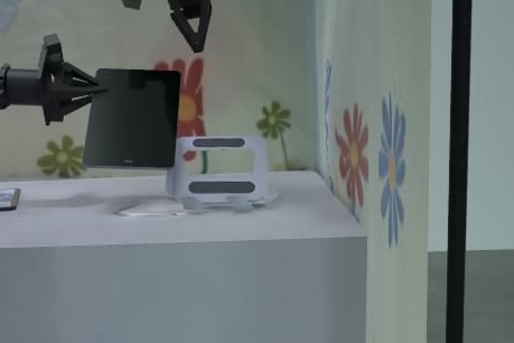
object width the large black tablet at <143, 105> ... 0.14 m.
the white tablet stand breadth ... 0.15 m.
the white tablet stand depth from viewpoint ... 1.27 m.
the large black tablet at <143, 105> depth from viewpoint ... 1.34 m.
